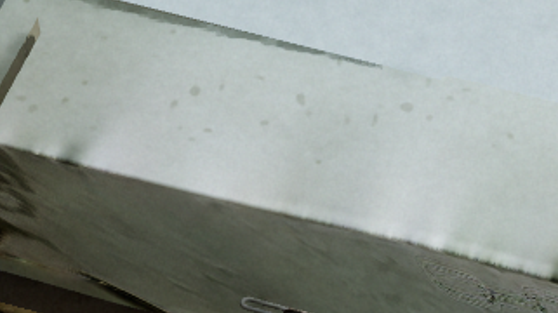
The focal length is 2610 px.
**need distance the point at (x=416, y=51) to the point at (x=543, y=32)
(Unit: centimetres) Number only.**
14

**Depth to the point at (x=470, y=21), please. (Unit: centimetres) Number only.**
271

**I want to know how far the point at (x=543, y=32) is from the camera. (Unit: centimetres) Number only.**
270

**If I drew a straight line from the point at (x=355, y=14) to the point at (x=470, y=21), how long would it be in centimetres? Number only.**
12

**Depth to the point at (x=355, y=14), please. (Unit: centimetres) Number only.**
271

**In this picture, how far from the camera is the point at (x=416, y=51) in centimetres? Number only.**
267

